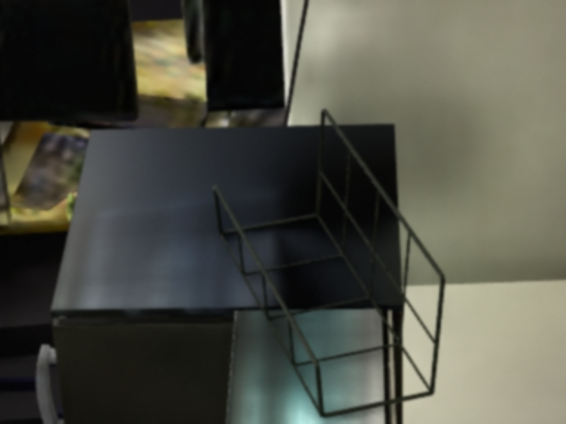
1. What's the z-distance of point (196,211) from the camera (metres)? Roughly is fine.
I'd say 1.7 meters.
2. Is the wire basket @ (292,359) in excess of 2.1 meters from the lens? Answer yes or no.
no
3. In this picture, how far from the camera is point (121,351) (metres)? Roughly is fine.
It's 1.6 meters away.
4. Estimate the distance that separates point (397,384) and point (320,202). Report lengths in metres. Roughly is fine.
Best guess: 0.2 meters.
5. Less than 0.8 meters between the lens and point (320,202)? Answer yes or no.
no
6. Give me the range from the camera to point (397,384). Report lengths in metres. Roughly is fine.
Depth: 1.6 meters.
